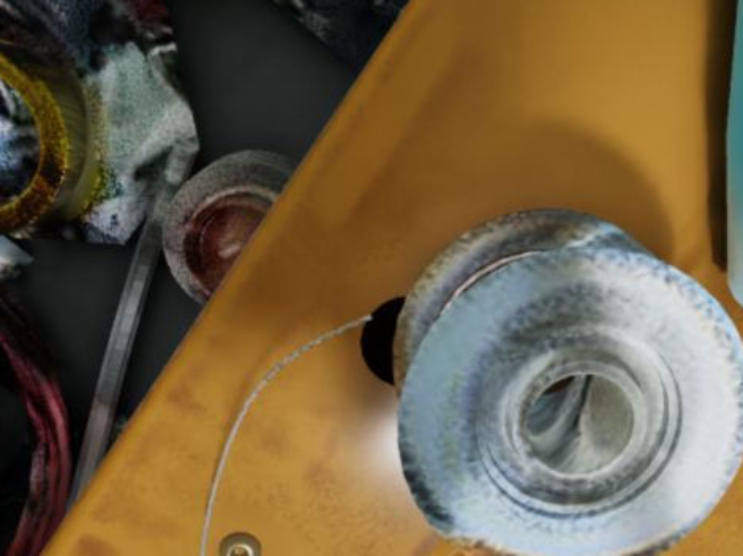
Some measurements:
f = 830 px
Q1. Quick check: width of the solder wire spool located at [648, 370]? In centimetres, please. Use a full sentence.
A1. Measured across, the solder wire spool located at [648, 370] comes to 6.3 centimetres.

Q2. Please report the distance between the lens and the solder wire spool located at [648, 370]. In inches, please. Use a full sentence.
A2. The solder wire spool located at [648, 370] sits 5.1 inches from the camera.

